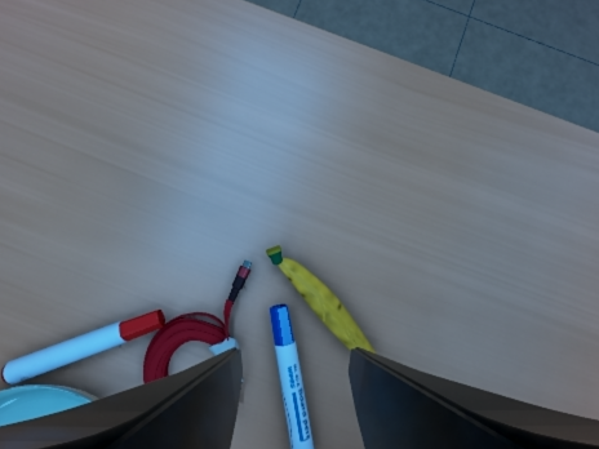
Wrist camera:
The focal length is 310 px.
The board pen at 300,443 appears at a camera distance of 9.9 inches.
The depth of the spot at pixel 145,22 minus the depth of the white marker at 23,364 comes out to 2.1 inches.
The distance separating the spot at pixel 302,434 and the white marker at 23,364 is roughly 9.0 inches.
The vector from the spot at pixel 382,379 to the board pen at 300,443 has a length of 9.1 inches.
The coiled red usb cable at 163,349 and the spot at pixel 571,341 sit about 14.4 inches from each other.
